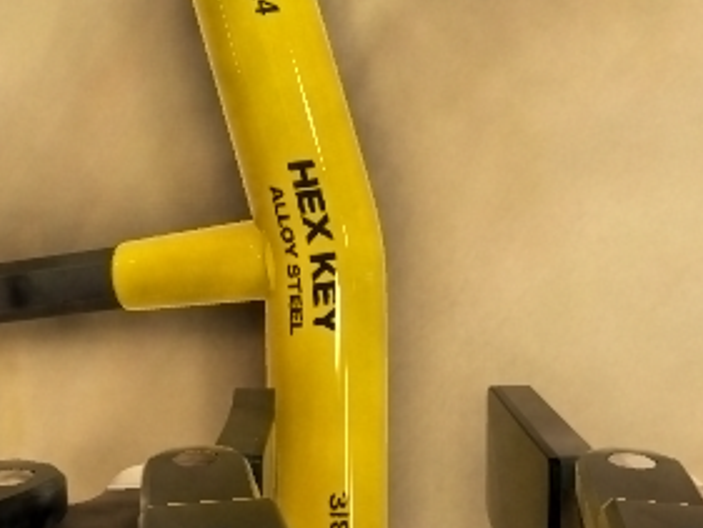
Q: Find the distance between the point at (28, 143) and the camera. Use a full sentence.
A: The depth of the point at (28, 143) is 173 mm.
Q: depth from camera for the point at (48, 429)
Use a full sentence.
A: Measured from the camera, the point at (48, 429) is 178 mm away.
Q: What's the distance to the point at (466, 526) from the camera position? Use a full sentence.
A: The point at (466, 526) lies at roughly 167 mm from the camera.
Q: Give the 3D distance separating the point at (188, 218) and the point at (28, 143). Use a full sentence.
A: The distance of the point at (188, 218) from the point at (28, 143) is about 37 mm.
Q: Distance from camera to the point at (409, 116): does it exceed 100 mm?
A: Yes
